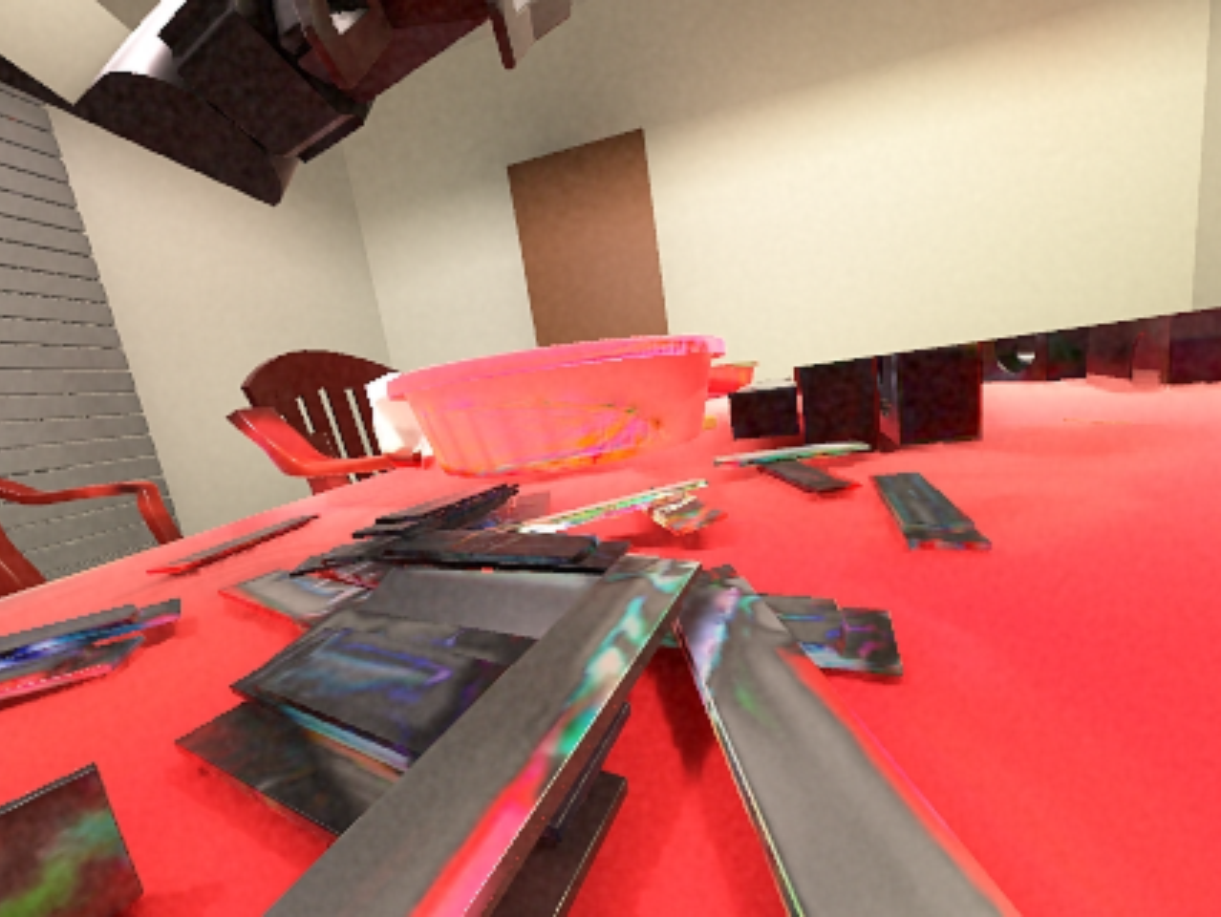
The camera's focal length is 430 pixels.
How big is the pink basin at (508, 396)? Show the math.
Actual span ≈ 13.1 cm
Edge pixels: (418, 426), (707, 389)
Apparent span = √((707 − 418)² + (426 − 389)²) = 291 px
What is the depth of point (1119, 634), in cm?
4.1
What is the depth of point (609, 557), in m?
0.060
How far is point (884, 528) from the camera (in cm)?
7.4
